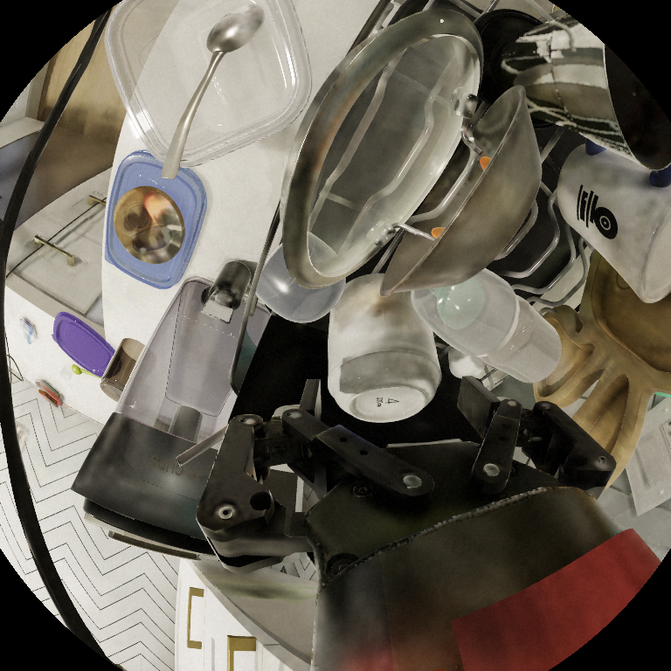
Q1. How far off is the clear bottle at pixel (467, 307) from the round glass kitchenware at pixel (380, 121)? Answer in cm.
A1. 12.6

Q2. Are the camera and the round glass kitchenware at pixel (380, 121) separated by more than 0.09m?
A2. nope

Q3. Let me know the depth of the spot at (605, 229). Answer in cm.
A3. 10.0

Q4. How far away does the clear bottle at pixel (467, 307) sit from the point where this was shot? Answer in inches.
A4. 6.1

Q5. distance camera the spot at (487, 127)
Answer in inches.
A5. 4.4

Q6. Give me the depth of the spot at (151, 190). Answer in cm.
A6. 19.1

